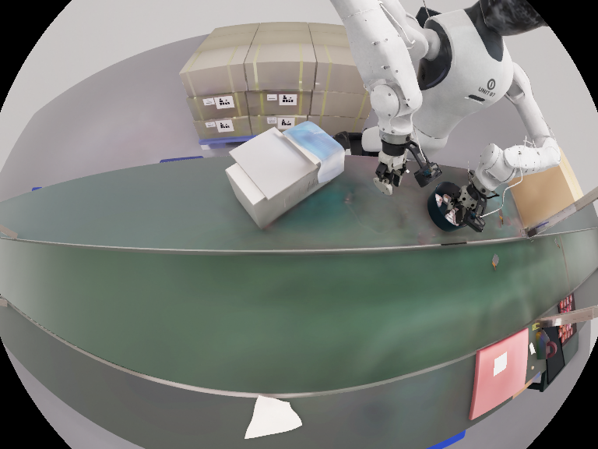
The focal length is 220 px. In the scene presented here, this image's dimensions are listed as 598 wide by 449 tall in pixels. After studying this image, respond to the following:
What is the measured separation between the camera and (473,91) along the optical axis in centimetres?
39.3

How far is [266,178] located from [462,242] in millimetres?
707

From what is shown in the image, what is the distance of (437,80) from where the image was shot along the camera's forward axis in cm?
45.4

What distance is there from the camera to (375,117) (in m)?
1.994

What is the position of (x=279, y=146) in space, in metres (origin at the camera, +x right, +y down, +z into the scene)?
(-0.052, -0.206, 0.554)

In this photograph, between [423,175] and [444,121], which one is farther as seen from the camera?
[444,121]

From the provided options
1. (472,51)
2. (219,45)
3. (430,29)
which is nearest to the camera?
(472,51)

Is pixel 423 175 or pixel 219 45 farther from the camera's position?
pixel 219 45

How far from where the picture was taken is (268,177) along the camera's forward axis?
0.515 metres

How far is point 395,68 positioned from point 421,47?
0.744 feet

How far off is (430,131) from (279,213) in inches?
24.74

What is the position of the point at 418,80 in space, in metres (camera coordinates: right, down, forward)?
(0.409, -0.491, 0.562)

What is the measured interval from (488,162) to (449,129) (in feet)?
1.014

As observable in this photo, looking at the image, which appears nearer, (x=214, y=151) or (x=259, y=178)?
(x=259, y=178)

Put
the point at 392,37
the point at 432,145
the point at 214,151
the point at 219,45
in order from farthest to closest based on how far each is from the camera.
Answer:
the point at 214,151
the point at 219,45
the point at 432,145
the point at 392,37

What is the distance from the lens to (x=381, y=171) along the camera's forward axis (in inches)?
19.39

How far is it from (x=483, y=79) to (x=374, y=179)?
44.7 cm

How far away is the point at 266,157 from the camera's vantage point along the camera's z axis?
1.767 ft

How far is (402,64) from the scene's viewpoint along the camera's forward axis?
0.292 m

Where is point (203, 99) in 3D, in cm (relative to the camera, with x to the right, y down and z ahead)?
(-66.3, -86.9, 126.0)

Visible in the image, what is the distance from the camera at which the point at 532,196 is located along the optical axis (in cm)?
62.2

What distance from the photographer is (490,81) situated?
1.124 ft

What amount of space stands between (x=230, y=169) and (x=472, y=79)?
0.699 metres
